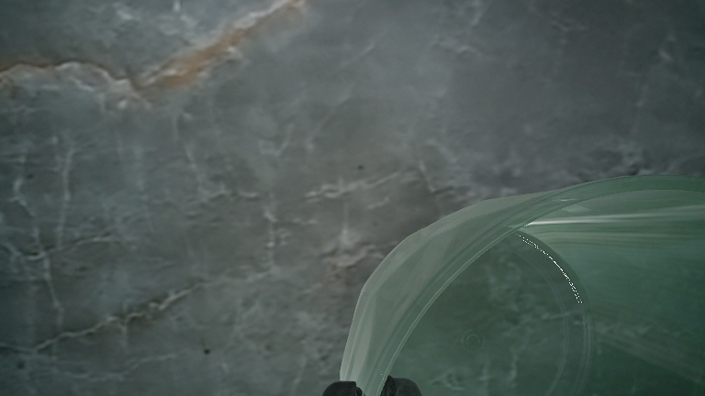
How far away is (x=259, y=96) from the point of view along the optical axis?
0.672ft

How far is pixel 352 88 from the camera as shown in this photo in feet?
0.68

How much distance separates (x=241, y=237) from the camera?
207mm

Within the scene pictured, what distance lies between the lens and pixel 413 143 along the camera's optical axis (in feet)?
0.69

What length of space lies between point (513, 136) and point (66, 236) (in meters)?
0.12

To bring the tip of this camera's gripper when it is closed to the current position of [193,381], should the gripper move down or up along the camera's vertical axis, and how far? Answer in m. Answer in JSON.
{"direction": "down", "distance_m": 0.020}

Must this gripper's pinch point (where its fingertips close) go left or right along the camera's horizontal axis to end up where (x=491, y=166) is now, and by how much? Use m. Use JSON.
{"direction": "right", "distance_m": 0.037}

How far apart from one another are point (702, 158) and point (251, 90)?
12.8 centimetres

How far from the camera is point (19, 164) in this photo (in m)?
0.20

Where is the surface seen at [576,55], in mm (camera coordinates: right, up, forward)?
(62, 39, 213)

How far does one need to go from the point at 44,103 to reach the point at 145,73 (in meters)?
0.03

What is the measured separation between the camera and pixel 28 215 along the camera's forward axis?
7.91 inches

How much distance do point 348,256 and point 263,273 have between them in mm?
23

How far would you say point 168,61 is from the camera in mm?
202

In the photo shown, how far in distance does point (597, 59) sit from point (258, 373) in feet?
0.42

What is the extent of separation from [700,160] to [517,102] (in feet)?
0.18

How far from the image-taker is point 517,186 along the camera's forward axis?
0.21 metres

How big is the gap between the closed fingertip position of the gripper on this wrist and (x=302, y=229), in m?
0.11

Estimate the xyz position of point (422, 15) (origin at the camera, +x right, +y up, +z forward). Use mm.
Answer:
(19, 49, 208)

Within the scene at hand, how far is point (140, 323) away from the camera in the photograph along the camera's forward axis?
20.5 centimetres

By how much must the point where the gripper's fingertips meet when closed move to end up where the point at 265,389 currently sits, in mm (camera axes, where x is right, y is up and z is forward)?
(-25, -22, 106)

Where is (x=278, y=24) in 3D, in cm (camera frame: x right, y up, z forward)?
(-2.0, 4.6, 20.4)
